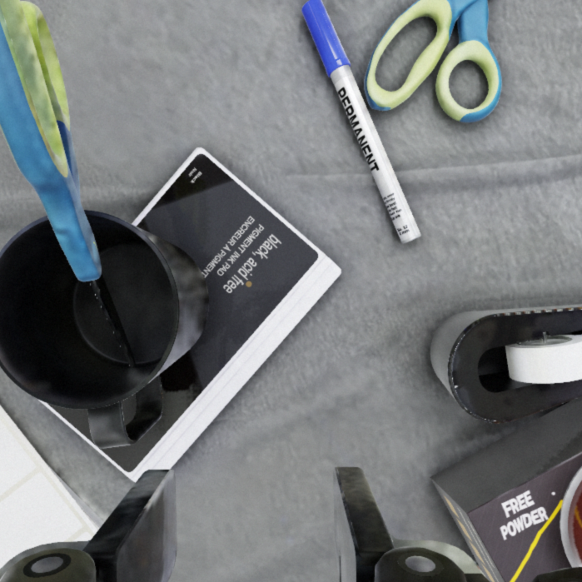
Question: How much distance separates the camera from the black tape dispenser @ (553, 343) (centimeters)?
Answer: The depth is 26.9 centimeters.

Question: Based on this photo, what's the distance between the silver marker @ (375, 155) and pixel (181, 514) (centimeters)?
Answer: approx 27.1 centimeters

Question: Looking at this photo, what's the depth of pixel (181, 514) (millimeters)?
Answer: I'd say 321 millimeters.

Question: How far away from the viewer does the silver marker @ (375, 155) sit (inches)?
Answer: 12.1 inches, roughly.

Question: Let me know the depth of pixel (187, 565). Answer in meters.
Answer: The camera is 0.322 meters from pixel (187, 565).

